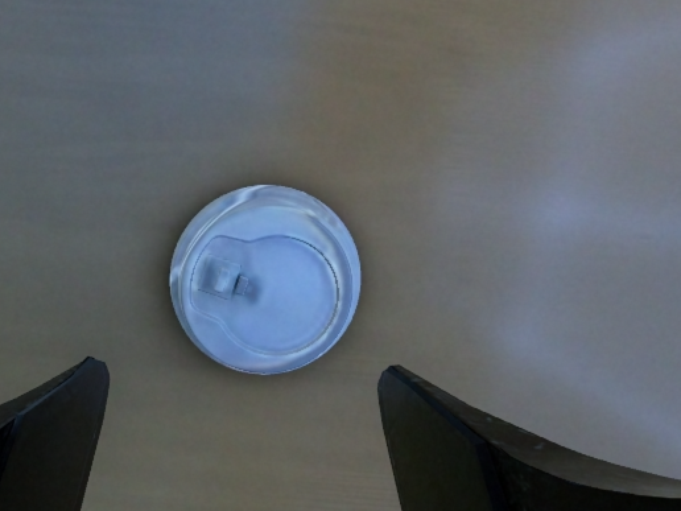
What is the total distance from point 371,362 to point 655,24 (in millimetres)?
157

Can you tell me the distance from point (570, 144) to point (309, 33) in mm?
109

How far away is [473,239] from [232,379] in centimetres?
11.8

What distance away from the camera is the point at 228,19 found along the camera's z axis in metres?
0.183

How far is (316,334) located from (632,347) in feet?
0.469

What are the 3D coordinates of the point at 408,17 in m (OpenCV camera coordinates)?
(0.018, -0.081, 0.197)

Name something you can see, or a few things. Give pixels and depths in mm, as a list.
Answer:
- lid [281, 272]: 186 mm

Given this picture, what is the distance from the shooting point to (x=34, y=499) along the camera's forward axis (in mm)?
81

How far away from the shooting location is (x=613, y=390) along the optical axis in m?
0.243

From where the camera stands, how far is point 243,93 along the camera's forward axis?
0.188 m

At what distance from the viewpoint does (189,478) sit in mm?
209

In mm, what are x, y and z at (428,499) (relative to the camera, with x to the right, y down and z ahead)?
(19, 59, 111)

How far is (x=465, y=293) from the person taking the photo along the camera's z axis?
22.0 cm

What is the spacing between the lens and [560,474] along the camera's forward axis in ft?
0.249

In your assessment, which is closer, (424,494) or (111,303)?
(424,494)

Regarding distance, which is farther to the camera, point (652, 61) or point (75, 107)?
point (652, 61)

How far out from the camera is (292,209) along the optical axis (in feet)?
0.594

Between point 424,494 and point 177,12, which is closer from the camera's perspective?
point 424,494
